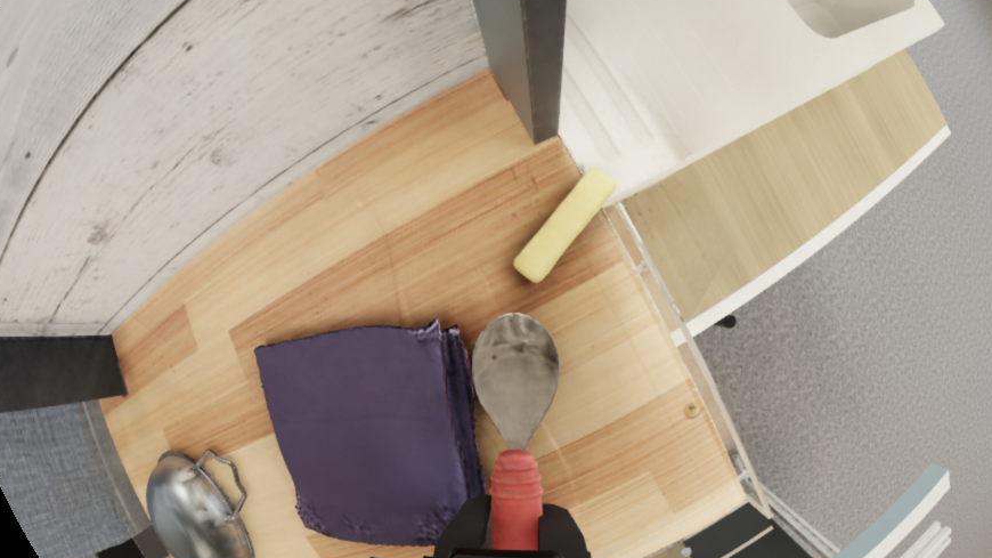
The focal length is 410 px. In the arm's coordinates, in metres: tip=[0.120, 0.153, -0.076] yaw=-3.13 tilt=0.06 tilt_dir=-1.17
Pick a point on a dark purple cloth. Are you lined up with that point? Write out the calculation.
Dark purple cloth: pixel (379, 470)
Going straight down, the gripper lands at: (522, 499)
Offset right in the image ≈ -0.066 m
Offset up in the image ≈ 0.012 m
Image right, in the arm's axes = (cos(yaw), sin(yaw)) = (cos(-3.13), sin(-3.13)) = (-1.000, -0.012)
Image up, in the arm's axes = (-sin(yaw), cos(yaw)) = (0.012, -1.000)
Move = offset right × image right + offset up × image up = -0.066 × (-1.000, -0.012) + 0.012 × (0.012, -1.000) = (0.066, -0.011) m
New position = tip + move = (0.120, 0.153) + (0.066, -0.011) = (0.186, 0.142) m
Length of the move = √(0.066² + (-0.011)²) = 0.067 m
Lined up (within 0.02 m)? 0.067 ≥ 0.02, so no
